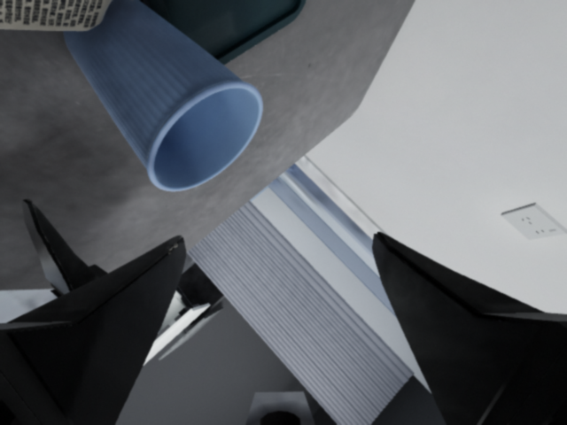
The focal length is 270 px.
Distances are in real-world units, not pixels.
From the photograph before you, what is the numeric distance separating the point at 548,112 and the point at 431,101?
207 millimetres

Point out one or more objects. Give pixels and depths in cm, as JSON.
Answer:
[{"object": "blue cup", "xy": [165, 90], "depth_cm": 13.0}]

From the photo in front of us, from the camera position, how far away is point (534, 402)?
58 millimetres

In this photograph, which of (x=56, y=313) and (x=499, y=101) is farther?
(x=499, y=101)

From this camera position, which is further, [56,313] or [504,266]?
[504,266]

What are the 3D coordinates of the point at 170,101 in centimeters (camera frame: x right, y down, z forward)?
(-5.4, -5.3, 12.9)

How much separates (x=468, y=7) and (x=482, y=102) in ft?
0.565

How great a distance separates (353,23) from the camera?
40.6 cm

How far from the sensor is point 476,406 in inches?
2.85

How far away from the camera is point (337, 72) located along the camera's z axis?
498 millimetres

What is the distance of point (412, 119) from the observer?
69.0cm

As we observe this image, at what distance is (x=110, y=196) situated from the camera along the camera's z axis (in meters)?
0.311

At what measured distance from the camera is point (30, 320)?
0.069m

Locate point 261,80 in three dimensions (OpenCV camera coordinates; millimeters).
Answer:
(-28, -170, 349)

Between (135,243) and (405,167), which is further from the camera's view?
(405,167)

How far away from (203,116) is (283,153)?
442 mm

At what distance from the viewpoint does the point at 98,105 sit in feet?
0.712

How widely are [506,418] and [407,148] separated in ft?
2.624
